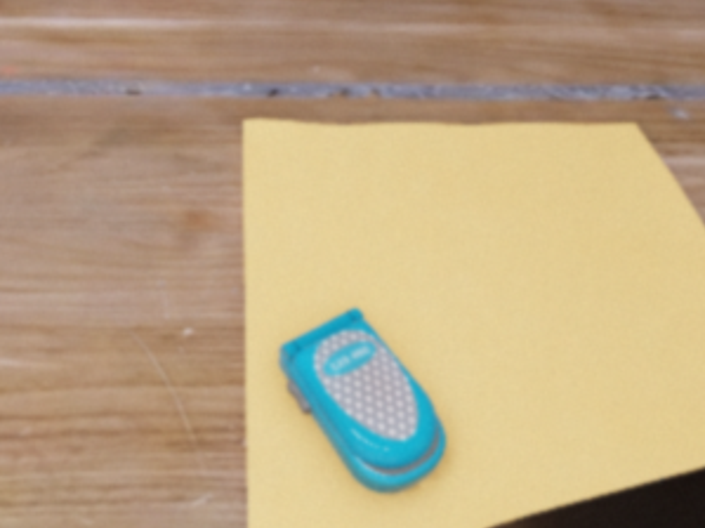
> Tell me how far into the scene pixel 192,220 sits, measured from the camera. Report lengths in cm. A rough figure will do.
Roughly 43 cm.
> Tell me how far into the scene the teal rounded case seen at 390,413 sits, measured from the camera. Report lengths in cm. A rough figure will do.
Roughly 33 cm.
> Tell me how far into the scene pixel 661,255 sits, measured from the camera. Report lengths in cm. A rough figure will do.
Roughly 46 cm.
